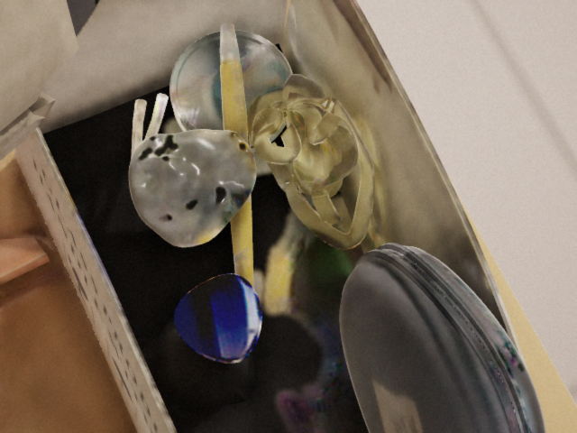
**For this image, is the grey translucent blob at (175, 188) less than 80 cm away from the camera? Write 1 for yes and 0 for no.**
1

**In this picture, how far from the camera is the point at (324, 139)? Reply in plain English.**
The point at (324, 139) sits 58.8 cm from the camera.

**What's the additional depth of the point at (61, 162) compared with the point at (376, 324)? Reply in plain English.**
Seen from the camera, the point at (61, 162) lies further off than the point at (376, 324) by about 8.3 cm.

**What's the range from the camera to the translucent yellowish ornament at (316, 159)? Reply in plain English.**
The translucent yellowish ornament at (316, 159) appears at a camera distance of 59.6 cm.

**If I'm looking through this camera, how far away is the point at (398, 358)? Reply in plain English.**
The z-distance from the camera to the point at (398, 358) is 53.3 cm.

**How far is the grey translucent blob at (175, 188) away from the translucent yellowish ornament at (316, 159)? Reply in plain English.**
Measured in 3D, the distance from the grey translucent blob at (175, 188) to the translucent yellowish ornament at (316, 159) is 4.4 cm.

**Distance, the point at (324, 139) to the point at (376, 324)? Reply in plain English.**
The actual distance between the point at (324, 139) and the point at (376, 324) is close to 7.3 cm.

